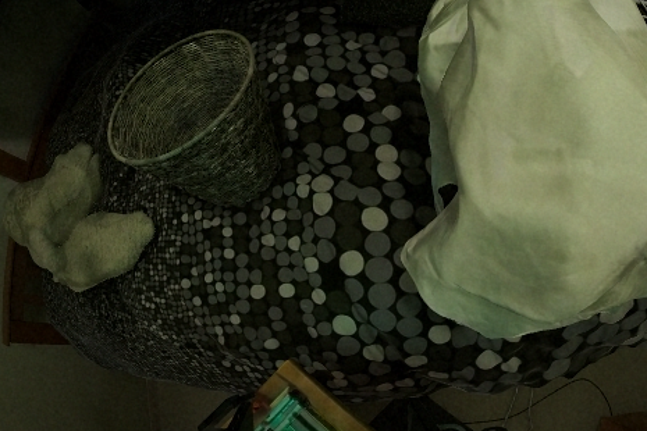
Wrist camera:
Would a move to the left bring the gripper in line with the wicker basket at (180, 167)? Yes
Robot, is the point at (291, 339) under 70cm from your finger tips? Yes
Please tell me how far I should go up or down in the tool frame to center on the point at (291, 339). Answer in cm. Go 7.7cm down.
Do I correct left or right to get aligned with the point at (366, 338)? Going by the photo, right.
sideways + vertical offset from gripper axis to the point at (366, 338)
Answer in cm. The gripper should go 7.6cm right and 6.3cm down.
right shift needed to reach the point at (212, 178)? No
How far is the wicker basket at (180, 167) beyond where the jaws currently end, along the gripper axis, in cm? Something like 24.0cm.
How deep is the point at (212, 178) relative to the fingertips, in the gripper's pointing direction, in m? That'd be 0.309m.
